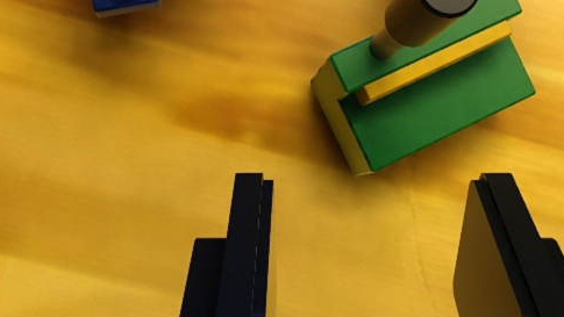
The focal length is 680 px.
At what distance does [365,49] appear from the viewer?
257 millimetres

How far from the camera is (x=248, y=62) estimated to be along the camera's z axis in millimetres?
308

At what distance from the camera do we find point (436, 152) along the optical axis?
0.313m

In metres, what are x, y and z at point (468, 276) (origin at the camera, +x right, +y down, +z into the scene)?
(0.035, 0.023, 0.129)

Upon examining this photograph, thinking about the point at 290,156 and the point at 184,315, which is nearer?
the point at 184,315

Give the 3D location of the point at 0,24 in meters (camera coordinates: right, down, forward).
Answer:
(-0.121, -0.057, 0.298)

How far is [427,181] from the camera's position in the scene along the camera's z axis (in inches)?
12.29

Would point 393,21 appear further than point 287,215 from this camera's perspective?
No

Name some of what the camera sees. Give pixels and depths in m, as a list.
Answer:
- pin (414, 7): 0.188 m

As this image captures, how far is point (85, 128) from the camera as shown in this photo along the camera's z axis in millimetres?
299

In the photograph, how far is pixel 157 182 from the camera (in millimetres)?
300

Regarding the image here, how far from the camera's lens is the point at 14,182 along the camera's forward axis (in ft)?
0.966

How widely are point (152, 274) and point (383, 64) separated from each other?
133 millimetres

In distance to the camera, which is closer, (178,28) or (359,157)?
(359,157)

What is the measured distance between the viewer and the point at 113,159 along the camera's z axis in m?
0.299

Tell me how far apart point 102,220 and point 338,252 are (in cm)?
10.4

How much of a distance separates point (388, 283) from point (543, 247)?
20.4 centimetres
